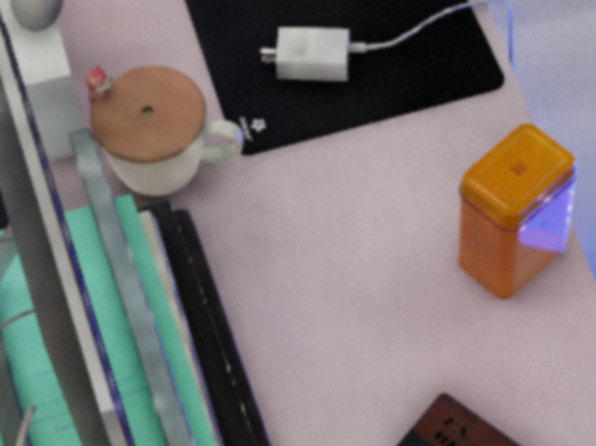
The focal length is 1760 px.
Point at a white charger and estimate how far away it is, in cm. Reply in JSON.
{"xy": [329, 58], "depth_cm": 162.5}
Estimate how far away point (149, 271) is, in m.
1.437
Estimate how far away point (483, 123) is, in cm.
159.8
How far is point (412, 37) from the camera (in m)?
1.668
